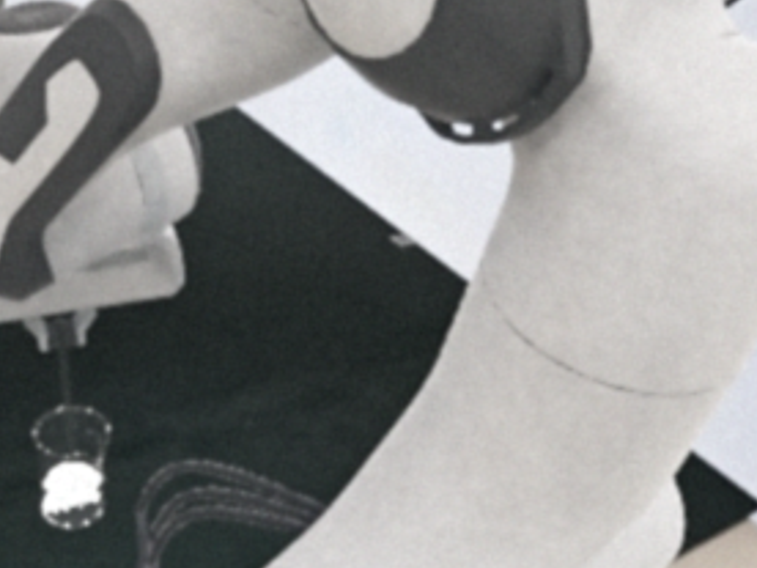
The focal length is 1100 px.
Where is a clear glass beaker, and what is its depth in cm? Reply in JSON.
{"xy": [78, 487], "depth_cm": 99.4}
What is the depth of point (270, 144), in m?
1.654
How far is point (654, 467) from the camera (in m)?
0.432
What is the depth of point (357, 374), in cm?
125.1
